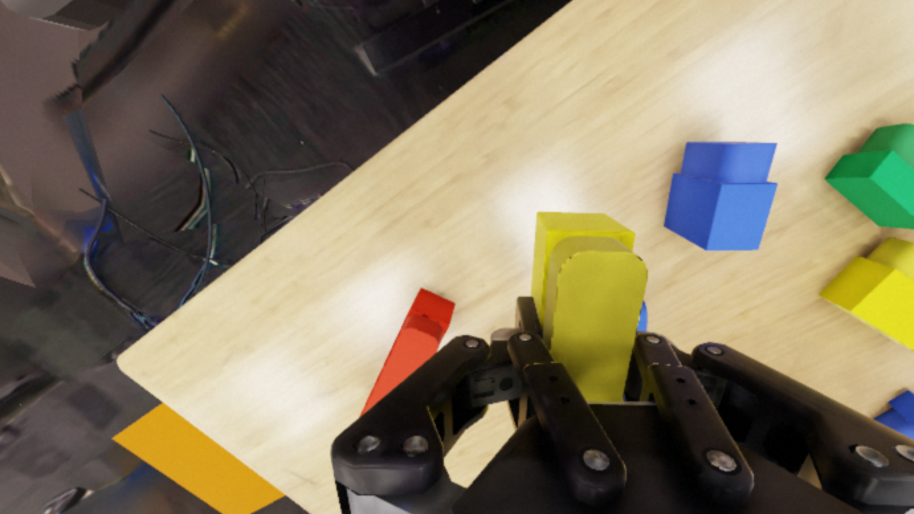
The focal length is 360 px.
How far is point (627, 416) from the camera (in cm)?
9.3
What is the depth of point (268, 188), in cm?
101.6
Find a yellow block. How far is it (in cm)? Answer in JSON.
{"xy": [910, 294], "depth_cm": 26.0}
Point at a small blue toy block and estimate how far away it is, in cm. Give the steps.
Location: (705, 212)
Edge pixels: (720, 142), (720, 250)
Size in pixels = 250 − 142 = 108 px
True size ≈ 6.1 cm
Distance from the camera = focal length × true size ÷ size in pixels = 360 × 6.1 ÷ 108 = 20.3 cm
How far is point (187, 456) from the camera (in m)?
1.457
